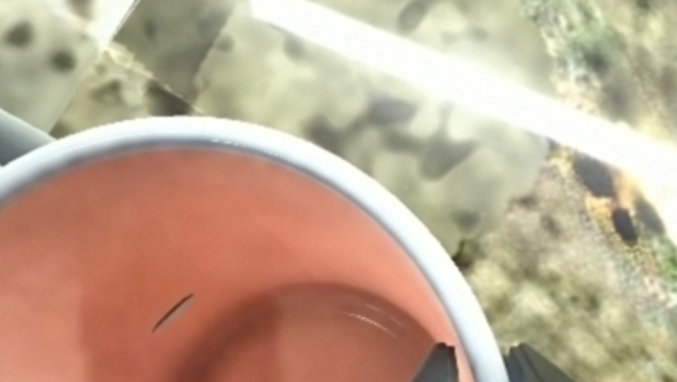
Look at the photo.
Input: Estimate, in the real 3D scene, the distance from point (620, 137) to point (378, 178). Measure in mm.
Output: 69 millimetres
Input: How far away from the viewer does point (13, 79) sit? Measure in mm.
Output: 243 millimetres
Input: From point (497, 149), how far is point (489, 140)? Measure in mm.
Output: 3 millimetres
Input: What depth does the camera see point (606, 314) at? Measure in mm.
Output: 205 millimetres
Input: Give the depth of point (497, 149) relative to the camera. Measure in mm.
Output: 222 millimetres
